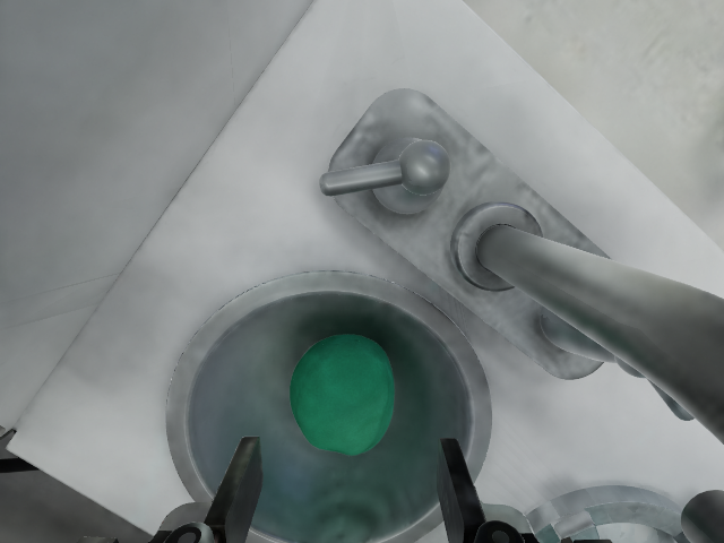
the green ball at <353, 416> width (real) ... 5.8 cm
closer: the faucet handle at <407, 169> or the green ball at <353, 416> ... the faucet handle
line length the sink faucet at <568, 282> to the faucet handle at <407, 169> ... 5.4 cm
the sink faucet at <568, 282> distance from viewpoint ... 10.3 cm
